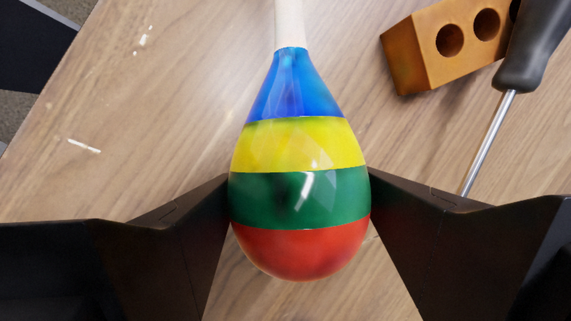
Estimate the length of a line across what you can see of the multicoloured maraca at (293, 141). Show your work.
Real span: about 4.5 cm
Endpoints: (237, 141), (357, 141)
Span in the image = 357 - 237 = 120 px
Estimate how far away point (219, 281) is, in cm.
19.6
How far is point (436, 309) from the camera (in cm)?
6.6
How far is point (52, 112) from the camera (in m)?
0.159
